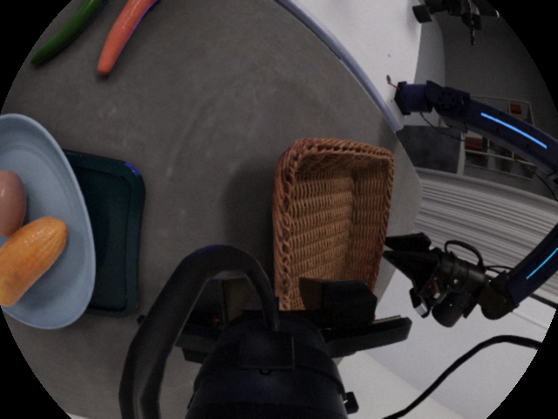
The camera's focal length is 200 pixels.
Operator: Say the depth of the orange corn cob near (x=52, y=243). [millimetres]
Robot: Roughly 79 millimeters from the viewpoint.
Operator: How far away does the red orange vegetable near (x=106, y=65) sit from the point where this was shot (millimetres)?
Robot: The depth is 92 millimeters.
Operator: which is deeper pixel (x=137, y=142) or pixel (x=350, y=340)
Robot: Looks like pixel (x=137, y=142).
Operator: does the camera sit more than 70 millimeters from pixel (x=196, y=339)
Robot: yes
